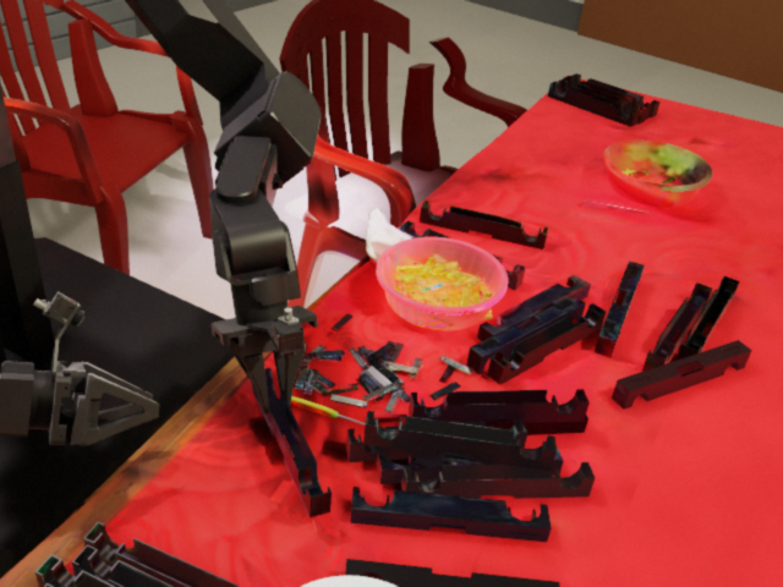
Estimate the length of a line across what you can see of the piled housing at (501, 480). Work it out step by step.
Physical size ≈ 19.7 cm
Edges: (401, 482), (594, 480)
Size in pixels = √((594 − 401)² + (482 − 480)²) = 193 px
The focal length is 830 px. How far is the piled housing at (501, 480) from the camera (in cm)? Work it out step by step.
Distance = focal length × physical size / size in pixels = 830 × 19.7 / 193 = 84.7 cm
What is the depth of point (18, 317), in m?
1.317
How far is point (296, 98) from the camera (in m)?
1.066
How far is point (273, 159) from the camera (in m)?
0.964
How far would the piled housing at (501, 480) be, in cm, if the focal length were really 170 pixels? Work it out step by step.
Distance = focal length × physical size / size in pixels = 170 × 19.7 / 193 = 17.4 cm
